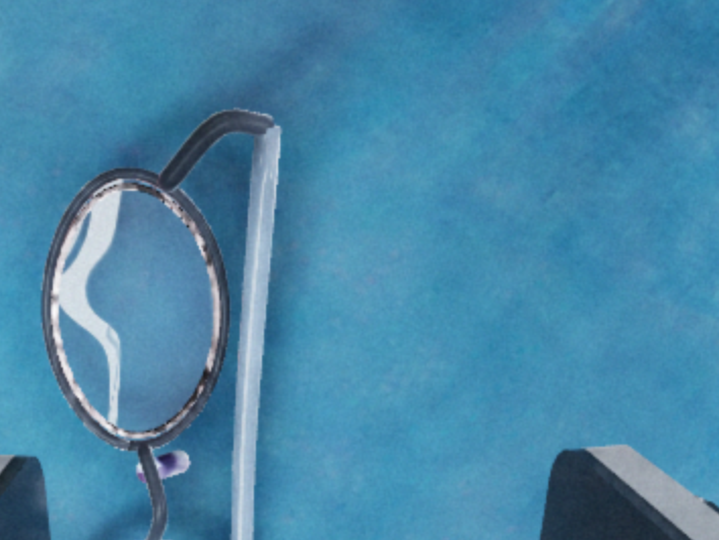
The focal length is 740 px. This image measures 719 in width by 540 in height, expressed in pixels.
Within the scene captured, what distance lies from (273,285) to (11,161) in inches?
2.02

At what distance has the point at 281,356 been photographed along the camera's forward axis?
13.1 cm

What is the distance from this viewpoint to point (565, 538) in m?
0.070

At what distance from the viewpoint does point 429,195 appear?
132 mm

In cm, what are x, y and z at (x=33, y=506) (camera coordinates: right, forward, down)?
(-3.0, 6.2, 2.2)

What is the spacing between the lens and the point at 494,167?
0.133 metres

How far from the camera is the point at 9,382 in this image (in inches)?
4.85

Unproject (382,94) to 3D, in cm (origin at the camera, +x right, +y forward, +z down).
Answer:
(0.5, 12.8, -3.1)

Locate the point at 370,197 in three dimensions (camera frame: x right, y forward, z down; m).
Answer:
(0.002, 0.130, -0.013)

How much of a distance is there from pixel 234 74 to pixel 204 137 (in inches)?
0.91

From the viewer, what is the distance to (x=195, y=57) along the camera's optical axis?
0.399 ft

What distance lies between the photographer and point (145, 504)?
5.13 inches

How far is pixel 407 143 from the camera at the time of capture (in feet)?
0.426

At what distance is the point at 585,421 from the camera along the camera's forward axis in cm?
14.4
